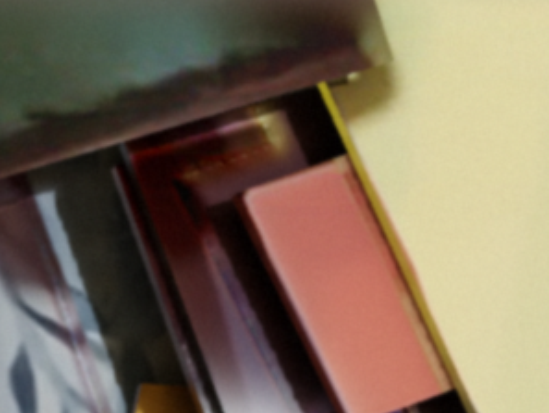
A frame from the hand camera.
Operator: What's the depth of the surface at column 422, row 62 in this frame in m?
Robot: ~0.393 metres.
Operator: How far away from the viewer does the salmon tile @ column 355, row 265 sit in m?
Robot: ~0.377 metres.
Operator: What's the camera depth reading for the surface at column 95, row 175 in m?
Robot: ~0.410 metres.
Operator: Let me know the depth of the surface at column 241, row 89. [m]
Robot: ~0.357 metres.
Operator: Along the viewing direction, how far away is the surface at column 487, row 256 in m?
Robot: ~0.384 metres.
